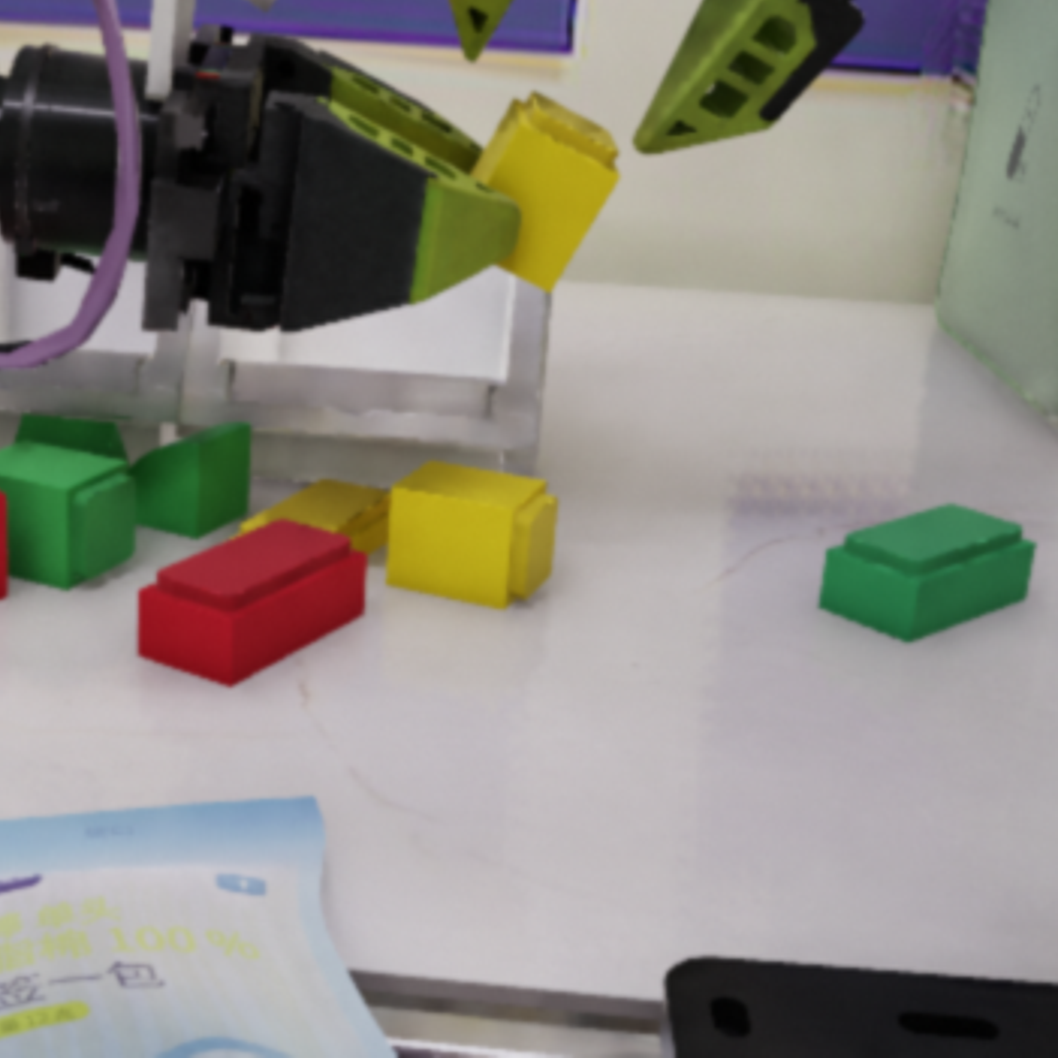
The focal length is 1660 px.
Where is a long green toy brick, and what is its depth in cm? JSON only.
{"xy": [929, 565], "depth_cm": 48.2}
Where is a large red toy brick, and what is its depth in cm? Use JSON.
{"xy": [218, 598], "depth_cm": 43.0}
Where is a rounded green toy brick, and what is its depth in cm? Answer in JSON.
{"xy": [170, 498], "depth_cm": 53.6}
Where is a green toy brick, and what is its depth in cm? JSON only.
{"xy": [82, 516], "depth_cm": 48.1}
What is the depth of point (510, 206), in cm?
45.5
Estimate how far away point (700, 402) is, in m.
0.73
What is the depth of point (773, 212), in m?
0.99
